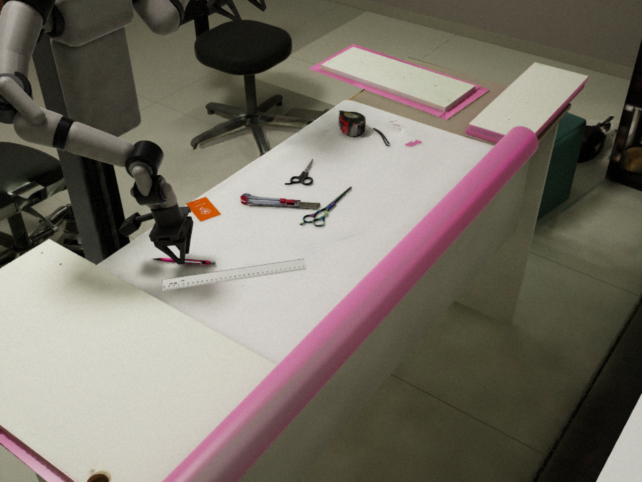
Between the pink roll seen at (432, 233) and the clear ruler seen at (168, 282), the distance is 0.57m.
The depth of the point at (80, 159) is 2.04m.
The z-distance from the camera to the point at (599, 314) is 2.78m.
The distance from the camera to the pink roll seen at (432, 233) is 1.61m.
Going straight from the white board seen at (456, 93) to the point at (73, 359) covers 1.36m.
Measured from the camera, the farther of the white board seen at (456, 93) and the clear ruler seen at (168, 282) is the white board.
